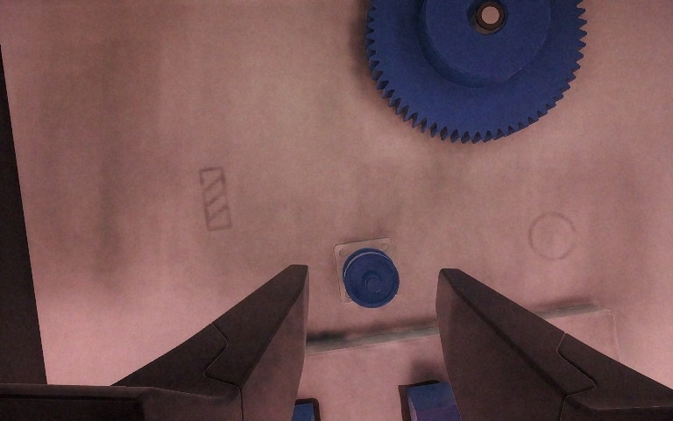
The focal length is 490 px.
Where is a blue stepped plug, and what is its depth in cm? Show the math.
Pixel: (374, 289)
Edge pixels: (345, 287), (396, 268)
Span in pixels = sqrt((396 - 345)^2 + (287 - 268)^2) = 54 px
Physical span: about 1.3 cm
Distance from the camera = focal length * physical span / span in pixels = 490 * 1.3 / 54 = 11.8 cm
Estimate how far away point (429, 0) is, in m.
0.128
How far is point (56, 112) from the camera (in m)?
0.149
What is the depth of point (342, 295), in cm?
14.6
